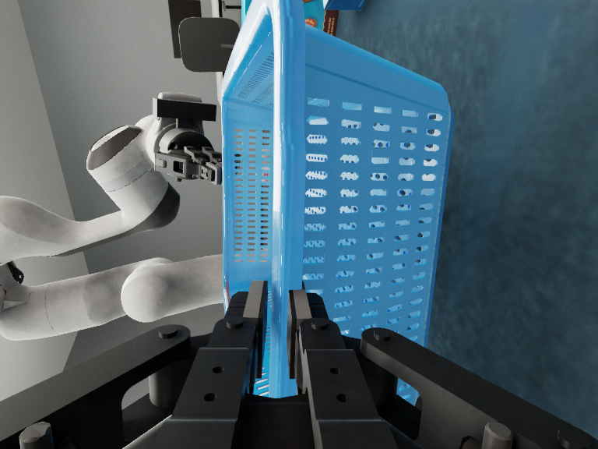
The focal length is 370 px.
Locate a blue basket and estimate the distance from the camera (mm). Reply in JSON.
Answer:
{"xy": [248, 89], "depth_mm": 345}

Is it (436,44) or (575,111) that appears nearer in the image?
(575,111)

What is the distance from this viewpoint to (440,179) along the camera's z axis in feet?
0.628

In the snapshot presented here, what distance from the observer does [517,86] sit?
0.834 ft

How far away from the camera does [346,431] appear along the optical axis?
0.062m

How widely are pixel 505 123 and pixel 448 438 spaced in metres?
0.246

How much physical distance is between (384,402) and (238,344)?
4.5cm

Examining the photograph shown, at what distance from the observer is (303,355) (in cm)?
9.8

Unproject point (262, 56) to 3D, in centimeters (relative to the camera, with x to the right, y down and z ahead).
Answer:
(-2.2, -10.1, 22.3)

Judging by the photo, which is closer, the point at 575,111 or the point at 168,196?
the point at 575,111

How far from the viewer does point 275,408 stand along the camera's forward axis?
7.9cm

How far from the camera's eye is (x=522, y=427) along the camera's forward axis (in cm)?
7.5

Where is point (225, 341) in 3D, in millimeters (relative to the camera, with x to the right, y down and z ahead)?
(-20, 32, 102)

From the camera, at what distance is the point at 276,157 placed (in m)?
0.139

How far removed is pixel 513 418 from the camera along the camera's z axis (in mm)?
77

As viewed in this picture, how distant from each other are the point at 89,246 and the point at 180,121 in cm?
30.1

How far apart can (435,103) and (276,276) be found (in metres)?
0.115

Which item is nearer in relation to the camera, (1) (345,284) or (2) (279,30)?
(2) (279,30)
